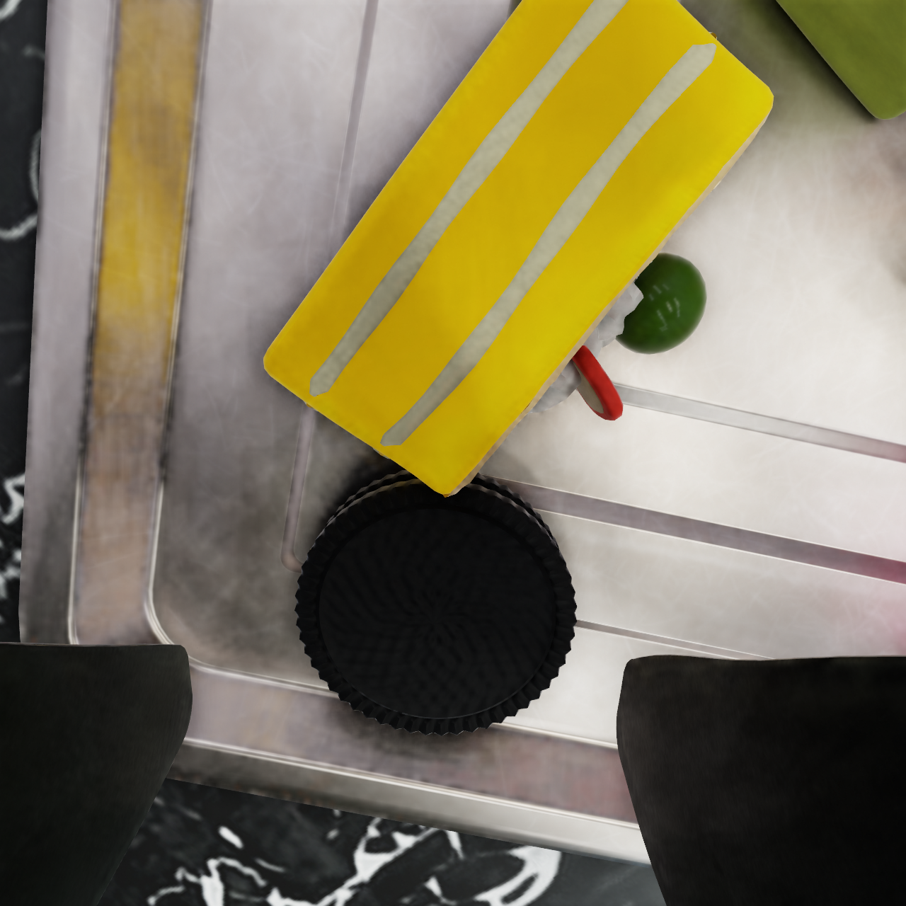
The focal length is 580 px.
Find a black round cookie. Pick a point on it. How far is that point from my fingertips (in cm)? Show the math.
Where the fingertips would meet: pixel (417, 638), depth ≈ 8.1 cm
Black round cookie: pixel (468, 610), depth ≈ 9.9 cm
Forward = object depth - fingertip depth = 9.9 - 8.1 = 1.8 cm
Right of the fingertips ≈ 0.7 cm
Down from the fingertips ≈ 0.1 cm
Straight-line distance = √(forward² + right² + down²) = √(1.8² + 0.7² + 0.1²) = 1.9 cm
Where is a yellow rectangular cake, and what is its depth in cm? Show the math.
Position in the image: (575, 114)
Edge pixels: (392, 460), (707, 30)
Span in the image = √((707 - 392)² + (460 - 30)²) = 533 px
True span ≈ 6.3 cm
Distance = focal length × true span / span in the image = 580 × 6.3 / 533 = 6.9 cm
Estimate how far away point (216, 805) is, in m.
0.13
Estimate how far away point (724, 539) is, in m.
0.11
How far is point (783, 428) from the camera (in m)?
0.10
